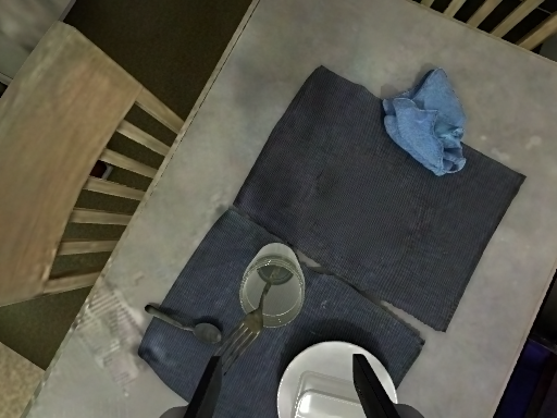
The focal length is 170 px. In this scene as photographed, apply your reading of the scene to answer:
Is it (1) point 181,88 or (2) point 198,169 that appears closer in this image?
(2) point 198,169

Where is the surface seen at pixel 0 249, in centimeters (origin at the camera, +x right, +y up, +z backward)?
(-40.1, -5.9, -24.5)

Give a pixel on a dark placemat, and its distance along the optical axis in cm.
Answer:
[362,194], 32.4 cm

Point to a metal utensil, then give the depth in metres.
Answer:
(207, 334), 0.309 metres

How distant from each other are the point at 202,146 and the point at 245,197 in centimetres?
13.5

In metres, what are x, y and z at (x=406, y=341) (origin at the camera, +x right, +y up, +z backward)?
(0.227, -0.235, -0.303)

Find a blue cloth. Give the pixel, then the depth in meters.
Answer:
[424,118], 0.285 meters

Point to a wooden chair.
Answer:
(49, 130)

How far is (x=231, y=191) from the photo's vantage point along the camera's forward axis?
1.090ft

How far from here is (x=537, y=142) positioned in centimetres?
32.6

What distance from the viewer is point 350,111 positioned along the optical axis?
13.10 inches

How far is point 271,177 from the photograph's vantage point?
0.329 m

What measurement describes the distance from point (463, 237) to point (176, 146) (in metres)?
0.575

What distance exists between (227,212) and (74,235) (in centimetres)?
145.5

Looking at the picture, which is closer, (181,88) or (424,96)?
(424,96)

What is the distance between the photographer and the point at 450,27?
1.127ft

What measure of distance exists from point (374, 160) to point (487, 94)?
261 mm

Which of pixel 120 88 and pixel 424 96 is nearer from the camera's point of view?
pixel 120 88

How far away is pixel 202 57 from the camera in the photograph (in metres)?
1.157

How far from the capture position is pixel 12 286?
0.263 m

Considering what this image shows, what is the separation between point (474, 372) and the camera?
303 millimetres
